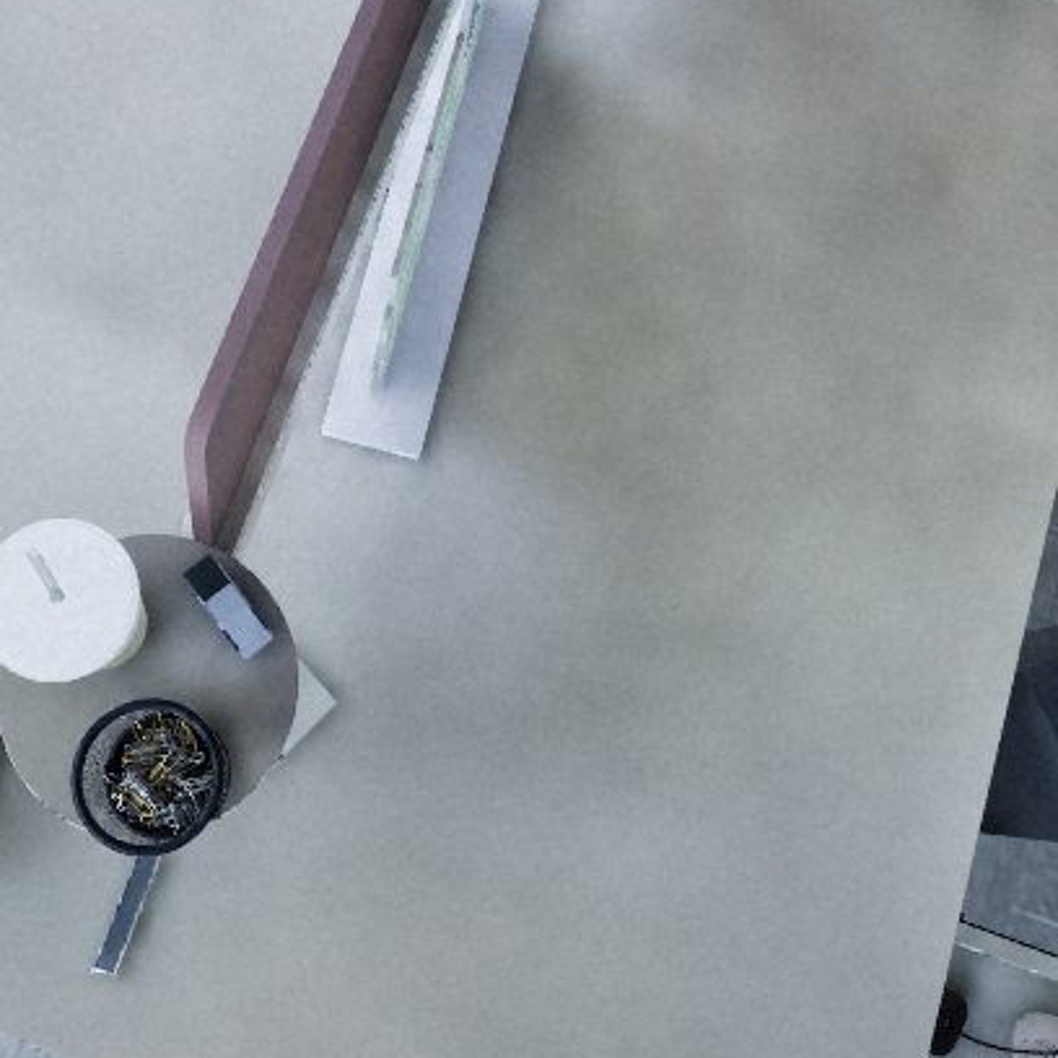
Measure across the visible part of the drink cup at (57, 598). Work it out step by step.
Actual size ~ 8.9 cm
Edge pixels: (32, 524), (83, 676)
Apparent size = sqrt((83 - 32)**2 + (676 - 524)**2) = 160 px
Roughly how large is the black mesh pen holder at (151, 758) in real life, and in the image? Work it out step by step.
Actual size ~ 8.7 cm
Edge pixels: (91, 834), (204, 720)
Apparent size = sqrt((204 - 91)**2 + (834 - 720)**2) = 161 px
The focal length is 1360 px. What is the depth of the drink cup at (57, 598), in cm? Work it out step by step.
Distance from the camera = focal length * actual size / apparent size = 1360 * 8.9 / 160 = 75.7 cm
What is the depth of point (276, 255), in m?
0.786
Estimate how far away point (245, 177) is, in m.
1.140
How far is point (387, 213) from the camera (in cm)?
112.1
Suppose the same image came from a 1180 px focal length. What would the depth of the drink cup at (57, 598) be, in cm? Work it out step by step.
Distance from the camera = focal length * actual size / apparent size = 1180 * 8.9 / 160 = 65.6 cm
